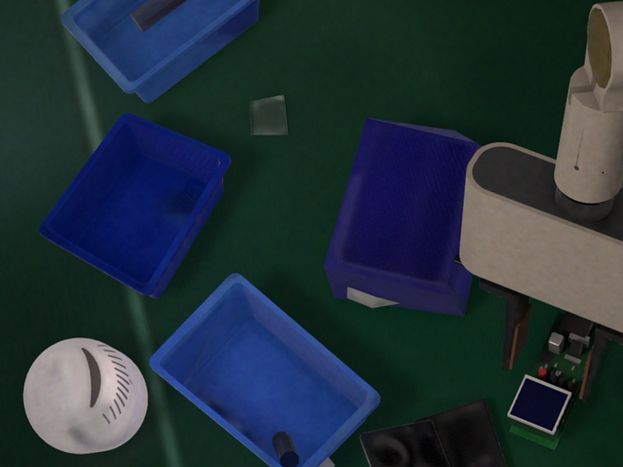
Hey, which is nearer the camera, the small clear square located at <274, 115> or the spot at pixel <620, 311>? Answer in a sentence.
The spot at pixel <620, 311> is closer to the camera.

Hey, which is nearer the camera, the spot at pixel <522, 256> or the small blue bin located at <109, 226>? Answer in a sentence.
The spot at pixel <522, 256> is closer to the camera.

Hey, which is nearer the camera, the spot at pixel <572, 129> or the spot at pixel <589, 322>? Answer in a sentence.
The spot at pixel <572, 129> is closer to the camera.

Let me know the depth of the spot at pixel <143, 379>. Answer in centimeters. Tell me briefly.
Around 142 centimetres.

